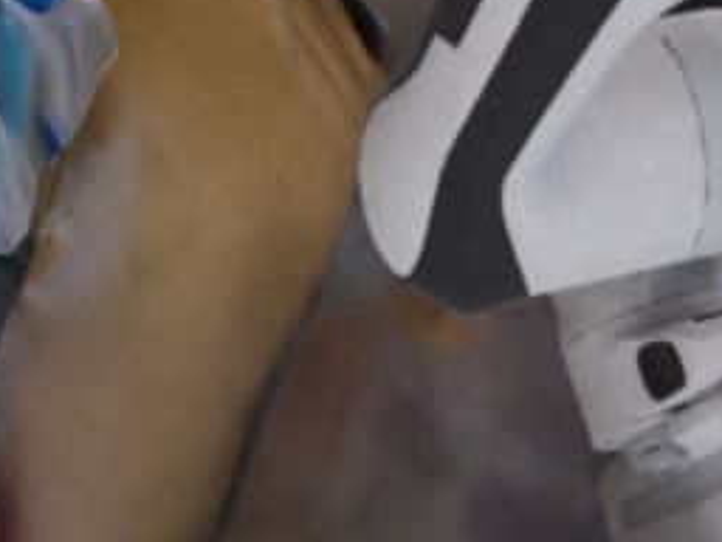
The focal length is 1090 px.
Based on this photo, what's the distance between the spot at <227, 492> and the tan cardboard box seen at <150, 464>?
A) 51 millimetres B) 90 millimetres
A) 51 millimetres
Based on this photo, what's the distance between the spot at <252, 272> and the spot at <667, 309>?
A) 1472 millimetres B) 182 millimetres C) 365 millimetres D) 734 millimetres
B) 182 millimetres
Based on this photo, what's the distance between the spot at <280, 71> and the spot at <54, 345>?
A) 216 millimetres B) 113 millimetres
A) 216 millimetres
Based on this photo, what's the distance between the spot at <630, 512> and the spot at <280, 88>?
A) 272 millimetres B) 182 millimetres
A) 272 millimetres
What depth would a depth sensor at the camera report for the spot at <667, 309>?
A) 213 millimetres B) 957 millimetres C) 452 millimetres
C) 452 millimetres
